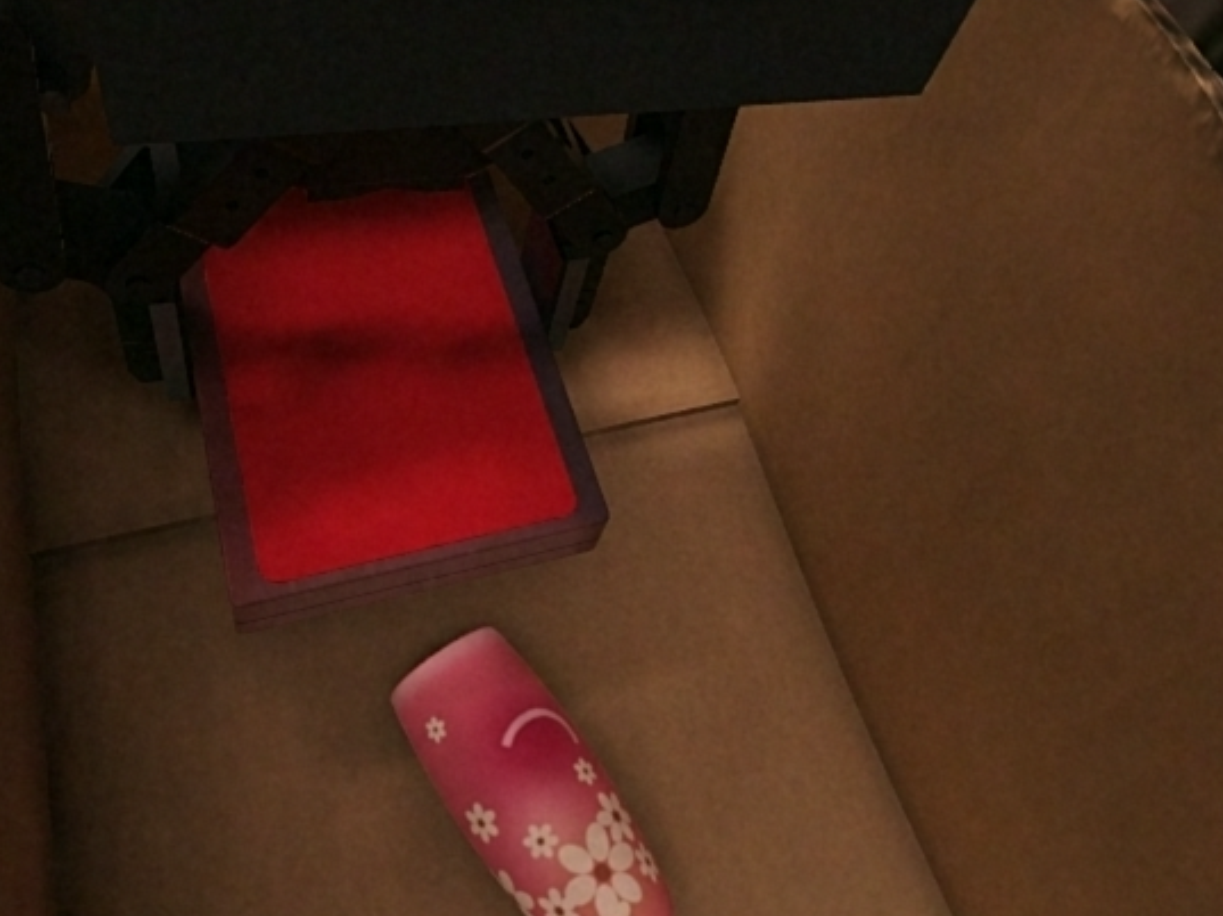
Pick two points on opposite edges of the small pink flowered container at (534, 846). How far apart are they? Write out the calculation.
Physical size ~ 3.1 cm
Edges: (478, 853), (603, 770)
Size in pixels = sqrt((603 - 478)**2 + (853 - 770)**2) = 150 px
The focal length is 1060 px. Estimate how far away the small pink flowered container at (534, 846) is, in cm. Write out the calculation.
Depth = focal length * physical size / size in pixels = 1060 * 3.1 / 150 = 21.9 cm
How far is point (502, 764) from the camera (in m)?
0.22
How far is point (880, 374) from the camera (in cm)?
23.7
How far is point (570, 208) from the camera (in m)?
0.22
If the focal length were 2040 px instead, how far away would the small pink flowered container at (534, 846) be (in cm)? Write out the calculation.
Depth = focal length * physical size / size in pixels = 2040 * 3.1 / 150 = 42.2 cm
